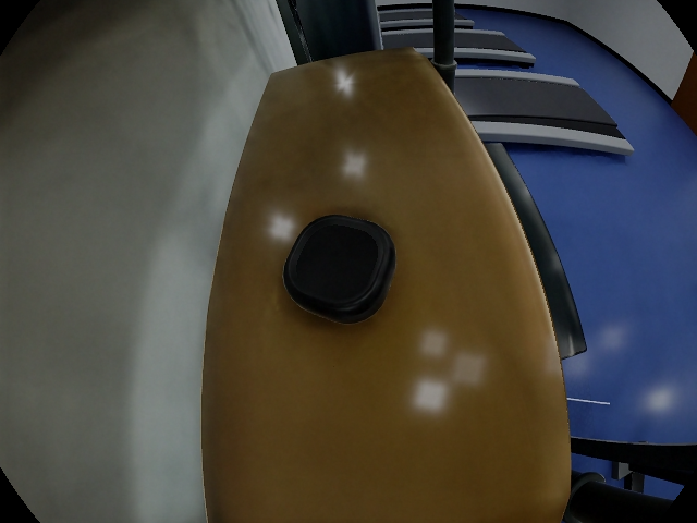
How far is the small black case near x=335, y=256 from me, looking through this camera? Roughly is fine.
approx. 14 centimeters
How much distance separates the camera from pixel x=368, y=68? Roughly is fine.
approx. 27 centimeters
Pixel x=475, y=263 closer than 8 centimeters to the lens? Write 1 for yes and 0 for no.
0
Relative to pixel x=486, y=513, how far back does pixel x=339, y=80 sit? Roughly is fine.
approx. 18 centimeters
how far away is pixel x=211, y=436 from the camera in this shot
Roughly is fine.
approx. 13 centimeters
